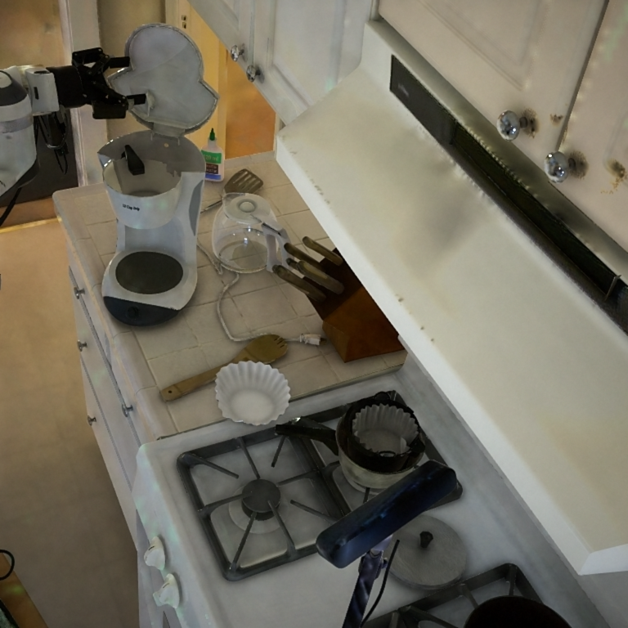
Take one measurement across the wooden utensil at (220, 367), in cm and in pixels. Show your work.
True span ≈ 27.9 cm
Edge pixels: (159, 392), (286, 341)
Apparent span = √((286 − 159)² + (392 − 341)²) = 137 px
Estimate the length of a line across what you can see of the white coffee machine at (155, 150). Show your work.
True span ≈ 58.8 cm
Edge pixels: (133, 326), (171, 25)
Apparent span = √((171 − 133)² + (326 − 25)²) = 303 px
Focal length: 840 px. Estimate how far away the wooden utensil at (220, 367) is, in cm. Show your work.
Depth = focal length × true span / apparent span = 840 × 27.9 / 137 = 171.1 cm
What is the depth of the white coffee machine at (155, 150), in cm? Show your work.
Depth = focal length × true span / apparent span = 840 × 58.8 / 303 = 163.0 cm
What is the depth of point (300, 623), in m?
1.30
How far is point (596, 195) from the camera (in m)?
0.81
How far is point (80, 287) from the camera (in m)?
2.03
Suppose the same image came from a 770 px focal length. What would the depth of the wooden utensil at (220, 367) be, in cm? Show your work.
Depth = focal length × true span / apparent span = 770 × 27.9 / 137 = 156.8 cm
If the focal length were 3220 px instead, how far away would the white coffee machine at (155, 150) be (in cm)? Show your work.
Depth = focal length × true span / apparent span = 3220 × 58.8 / 303 = 624.9 cm
